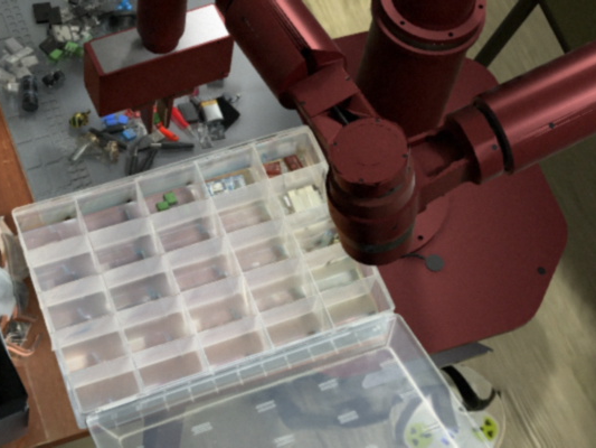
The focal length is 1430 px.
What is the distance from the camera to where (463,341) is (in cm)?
210.3

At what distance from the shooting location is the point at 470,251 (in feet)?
7.137

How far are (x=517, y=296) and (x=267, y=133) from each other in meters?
0.683

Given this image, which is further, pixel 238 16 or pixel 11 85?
pixel 11 85

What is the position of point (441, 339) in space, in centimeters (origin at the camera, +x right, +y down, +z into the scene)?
(21.0, 17.0, 209.9)

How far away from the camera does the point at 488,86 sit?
232.4 centimetres

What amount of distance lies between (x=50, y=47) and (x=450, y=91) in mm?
556

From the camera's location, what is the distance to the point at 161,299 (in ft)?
4.762

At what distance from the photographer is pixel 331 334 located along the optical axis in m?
1.453

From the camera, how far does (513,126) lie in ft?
3.844

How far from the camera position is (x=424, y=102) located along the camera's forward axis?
187.3 cm

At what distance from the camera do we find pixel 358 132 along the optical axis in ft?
3.747

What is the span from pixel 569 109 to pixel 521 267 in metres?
1.013

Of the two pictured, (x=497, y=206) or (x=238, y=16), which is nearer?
(x=238, y=16)

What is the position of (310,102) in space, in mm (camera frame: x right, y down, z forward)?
(10, -98, 1158)

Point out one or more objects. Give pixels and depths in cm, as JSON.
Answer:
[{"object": "plastic bag", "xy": [10, 263], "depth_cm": 147.8}]

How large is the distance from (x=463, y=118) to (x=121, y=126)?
0.519 m

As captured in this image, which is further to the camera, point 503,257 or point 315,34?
point 503,257
